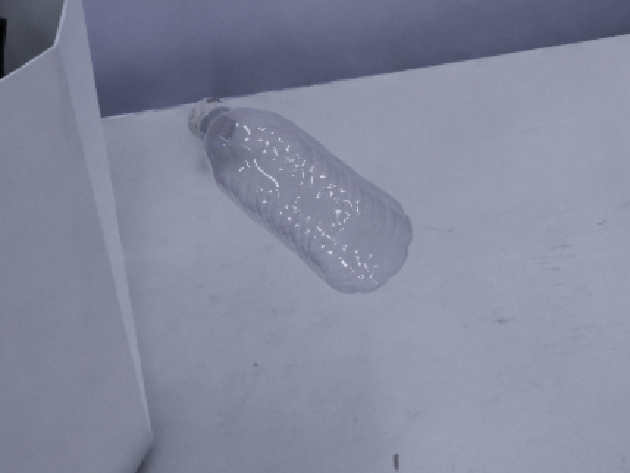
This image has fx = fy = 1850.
Operator: Tell me the distance from the viewpoint to the spot at pixel (200, 11).
Robot: 4.4 ft
Operator: Tell me the distance from the viewpoint to the clear plastic bottle @ (347, 251).
Robot: 3.6 ft
Operator: Tell me the distance from the viewpoint to the spot at pixel (353, 376).
Robot: 3.5 ft
Operator: Tell me the distance from the viewpoint to the spot at pixel (292, 457).
Robot: 3.4 ft
